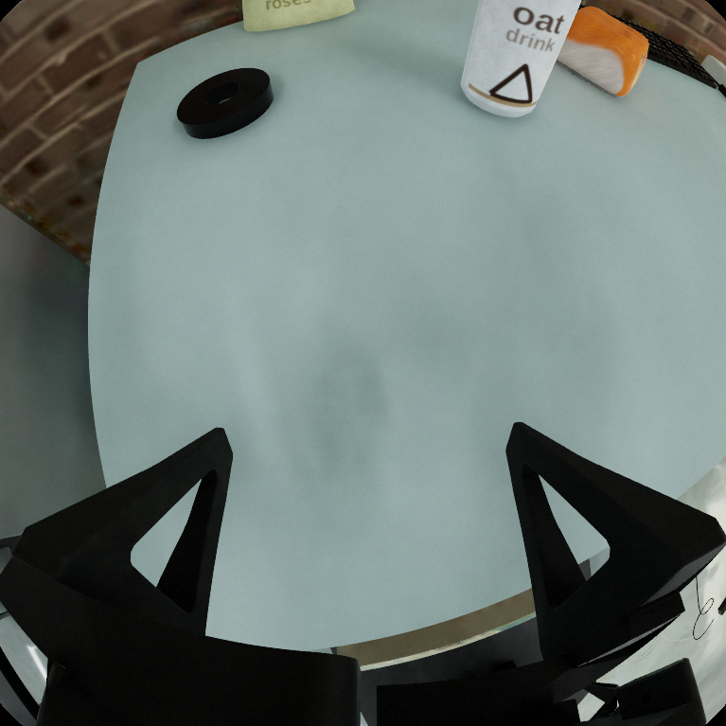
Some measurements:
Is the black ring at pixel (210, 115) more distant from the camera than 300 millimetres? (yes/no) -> no
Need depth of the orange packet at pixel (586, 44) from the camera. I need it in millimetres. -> about 189 millimetres
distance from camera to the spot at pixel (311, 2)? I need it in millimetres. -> about 220 millimetres
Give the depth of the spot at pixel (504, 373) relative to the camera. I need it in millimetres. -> about 172 millimetres
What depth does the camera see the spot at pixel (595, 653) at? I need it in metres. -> about 0.046 metres
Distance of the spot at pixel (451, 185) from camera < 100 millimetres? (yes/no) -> no
